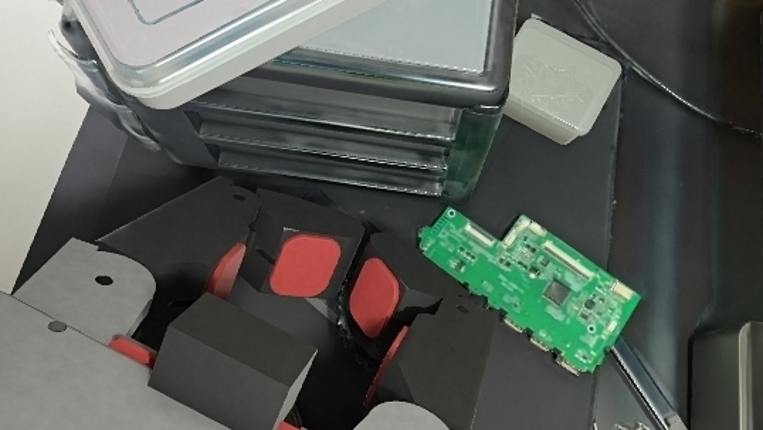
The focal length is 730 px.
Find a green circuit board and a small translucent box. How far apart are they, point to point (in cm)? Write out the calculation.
Green circuit board: at (515, 281), depth ≈ 42.3 cm
Small translucent box: at (560, 109), depth ≈ 42.9 cm
Difference across the image ≈ 10.4 cm
Depth difference = 42.9 − 42.3 = 0.6 cm
Total distance = √(difference across the image² + depth difference²) = √(10.4² + 0.6²) = 10.4 cm
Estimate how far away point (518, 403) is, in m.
0.411
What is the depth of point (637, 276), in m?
0.447
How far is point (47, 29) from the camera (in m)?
1.261
